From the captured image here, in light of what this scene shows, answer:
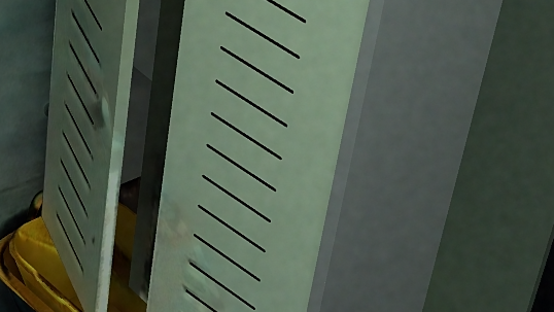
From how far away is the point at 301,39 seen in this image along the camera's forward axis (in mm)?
1462

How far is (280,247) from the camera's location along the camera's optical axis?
1.583 meters

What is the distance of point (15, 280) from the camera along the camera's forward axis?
72.82 inches

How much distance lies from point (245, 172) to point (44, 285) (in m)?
0.349

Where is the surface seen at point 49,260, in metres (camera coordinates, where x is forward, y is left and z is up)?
(1.928, 0.249, -0.114)

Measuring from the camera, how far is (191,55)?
156.2cm

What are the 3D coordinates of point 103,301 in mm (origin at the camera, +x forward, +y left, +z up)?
(1731, 171, -143)

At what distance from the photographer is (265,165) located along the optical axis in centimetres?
155.3

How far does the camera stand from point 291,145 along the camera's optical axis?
1.520 metres

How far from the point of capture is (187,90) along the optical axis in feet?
5.196

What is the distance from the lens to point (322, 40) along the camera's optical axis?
1.446 meters

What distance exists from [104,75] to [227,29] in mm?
147

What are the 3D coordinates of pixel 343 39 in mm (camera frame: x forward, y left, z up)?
(1430, -53, 93)

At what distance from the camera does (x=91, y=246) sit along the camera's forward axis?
5.642 ft

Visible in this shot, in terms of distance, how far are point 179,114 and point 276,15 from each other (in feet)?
0.586
